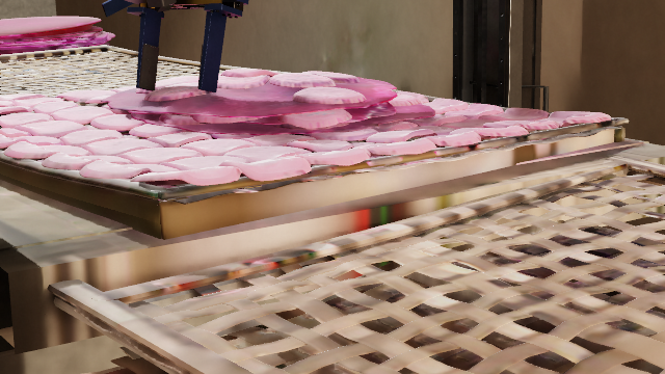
Prompt: how far the magenta disc at [240, 100] from point [174, 130]
Response: Around 0.3ft

Prompt: What's the depth to the magenta disc at [240, 100]?
Response: Around 4.1ft

Prompt: Find the distance between point [272, 113] and the camera.
Response: Around 3.9ft

Prompt: Which is nearer in depth, point [174, 130] or point [469, 36]?
Response: Point [174, 130]

Prompt: Is point [561, 234] out past 5ft from the camera?
Response: No

Prompt: distance camera point [239, 7]
Response: Around 4.1ft

